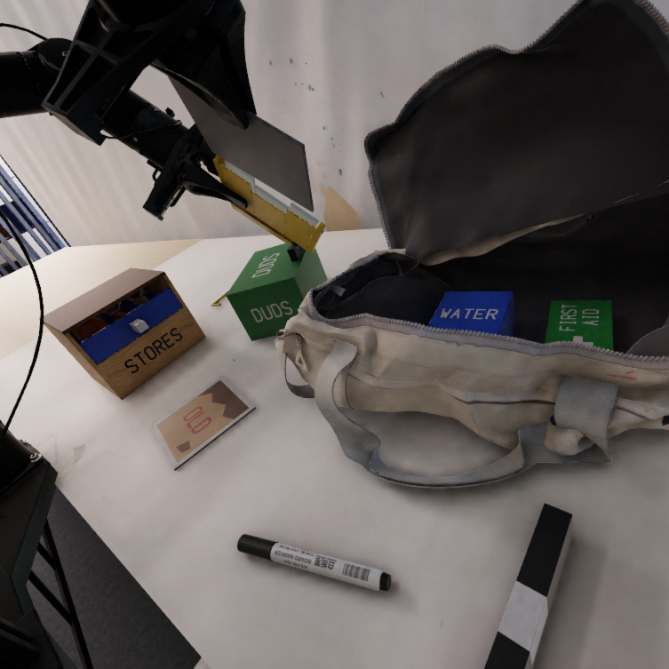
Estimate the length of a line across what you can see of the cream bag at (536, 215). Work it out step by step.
Real size ≈ 37.7 cm
Endpoints: (522, 48), (559, 462)
Size in the image = sqrt((559 - 522)^2 + (462 - 48)^2) = 416 px
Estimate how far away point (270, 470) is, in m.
0.406
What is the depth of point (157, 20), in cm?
17.8
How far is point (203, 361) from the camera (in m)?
0.644
